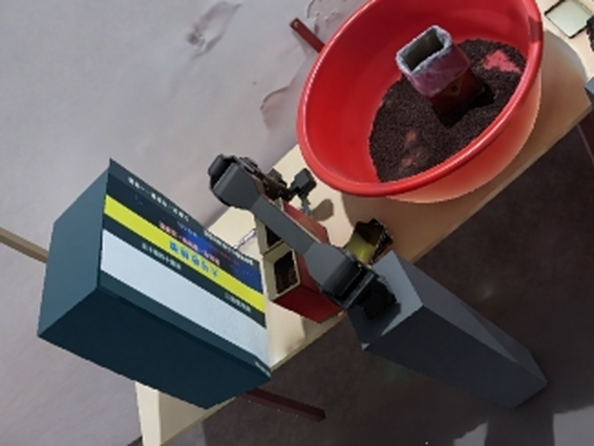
1. Straight-line distance, the square lid at (571, 24) to the large red plastic basin at (335, 97)?
About 0.64 m apart.
2. Please report the distance between the lens and the square lid at (571, 24).
1.12 m or so.
3. how far away is the open rectangular container at (435, 75) from the surface at (366, 273)
Straight line: 0.50 m.
4. From the surface at (318, 123), how far is the surface at (390, 44)?
Somewhere around 0.32 m.
5. Where along the depth axis is the large red plastic basin at (335, 97), counting from the camera?
About 1.39 m from the camera.
6. Has the open rectangular container at (435, 75) got more than 0.7 m of space between it and the camera? Return a boolean.
true
7. Depth reading at the surface at (366, 273)?
That's 0.93 m.
